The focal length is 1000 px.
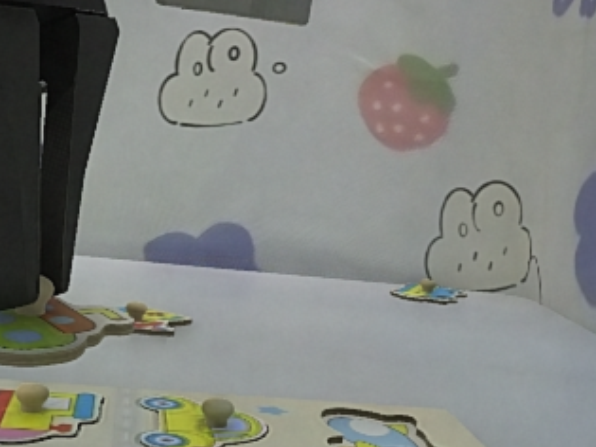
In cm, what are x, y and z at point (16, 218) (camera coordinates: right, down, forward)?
(-7.5, -0.1, 26.7)

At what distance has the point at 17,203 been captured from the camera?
0.871 ft

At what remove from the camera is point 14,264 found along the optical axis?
10.67 inches

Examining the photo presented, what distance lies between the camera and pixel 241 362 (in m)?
0.532

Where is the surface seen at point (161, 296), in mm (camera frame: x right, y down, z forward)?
(-96, 52, 704)

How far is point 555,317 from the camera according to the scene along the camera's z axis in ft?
2.642

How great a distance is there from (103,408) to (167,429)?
3.5 cm

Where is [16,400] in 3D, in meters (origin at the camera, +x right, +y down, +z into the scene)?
(-0.114, 0.071, 0.394)

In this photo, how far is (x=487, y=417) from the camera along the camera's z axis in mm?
477

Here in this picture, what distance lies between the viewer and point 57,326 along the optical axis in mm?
275

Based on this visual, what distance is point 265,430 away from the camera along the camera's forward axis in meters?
0.392

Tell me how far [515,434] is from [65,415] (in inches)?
8.00

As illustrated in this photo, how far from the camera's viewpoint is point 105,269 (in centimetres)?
78.7

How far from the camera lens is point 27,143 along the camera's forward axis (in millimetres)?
264
